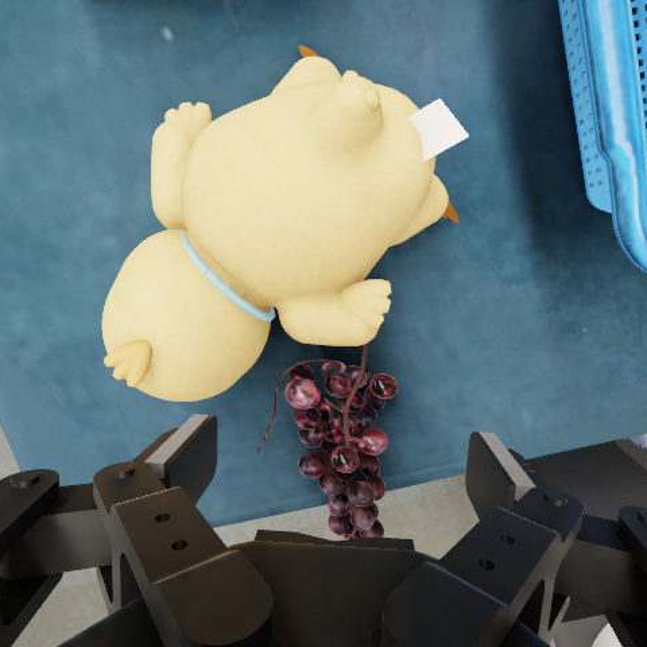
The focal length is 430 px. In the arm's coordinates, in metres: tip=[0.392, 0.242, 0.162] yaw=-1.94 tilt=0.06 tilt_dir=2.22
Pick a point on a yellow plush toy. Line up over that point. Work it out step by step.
Yellow plush toy: at (231, 213)
Spot straight below the gripper: (357, 335)
Error right in the picture ~ -0.062 m
Error up in the picture ~ 0.078 m
Picture right, in the arm's axes = (cos(yaw), sin(yaw)) = (cos(-1.94), sin(-1.94)) = (-0.361, -0.933)
Picture up, in the arm's axes = (-sin(yaw), cos(yaw)) = (0.933, -0.361)
Move = error right * picture right + error up * picture up = -0.062 * (-0.361, -0.933) + 0.078 * (0.933, -0.361) = (0.095, 0.030) m
Target = tip + move = (0.392, 0.242) + (0.095, 0.030) = (0.487, 0.272) m
Length of the move = sqrt(0.095**2 + 0.030**2) = 0.100 m
Already lined up (within 0.02 m)? 0.100 >= 0.02, so no
